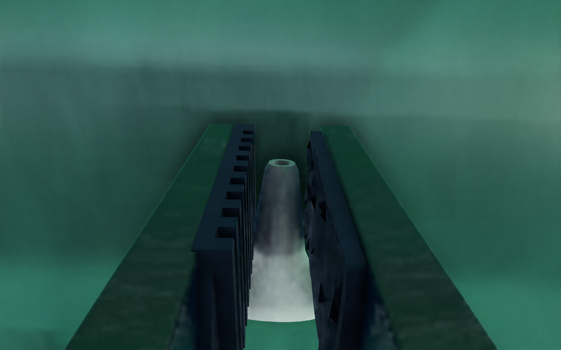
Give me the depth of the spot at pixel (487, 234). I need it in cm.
~9.1 centimetres
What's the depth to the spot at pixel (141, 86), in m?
~0.079 metres
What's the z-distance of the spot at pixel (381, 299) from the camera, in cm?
~3.0 centimetres
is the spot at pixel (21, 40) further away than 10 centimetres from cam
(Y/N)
N
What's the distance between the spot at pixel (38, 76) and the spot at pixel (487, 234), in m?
~0.112 metres
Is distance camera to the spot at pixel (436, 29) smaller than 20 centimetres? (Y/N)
Y
